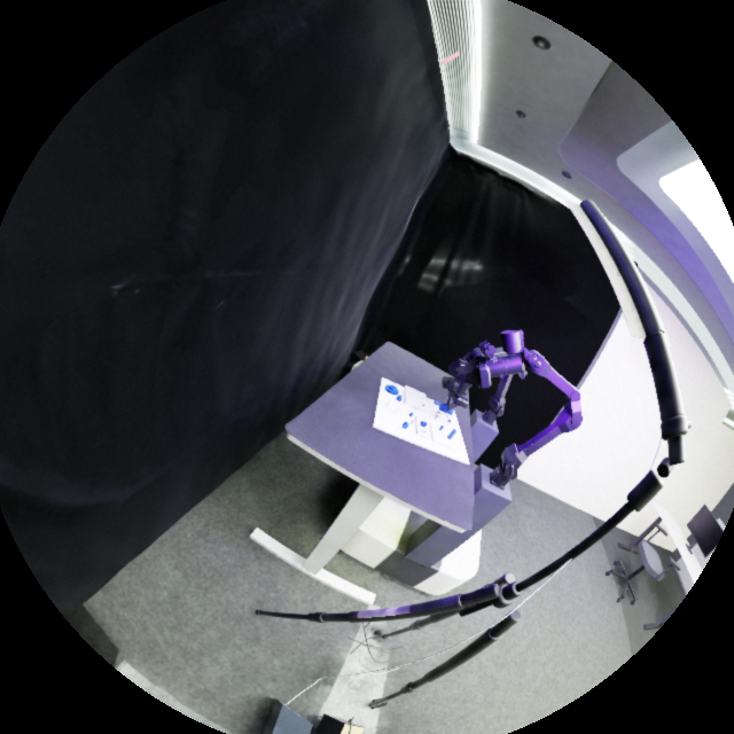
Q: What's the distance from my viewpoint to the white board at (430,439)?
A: 36.5 inches.
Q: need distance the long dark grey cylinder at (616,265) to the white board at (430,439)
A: 31.0 inches.
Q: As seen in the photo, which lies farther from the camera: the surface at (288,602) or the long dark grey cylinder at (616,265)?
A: The surface at (288,602).
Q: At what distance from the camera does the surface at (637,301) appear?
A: 11.1 inches.
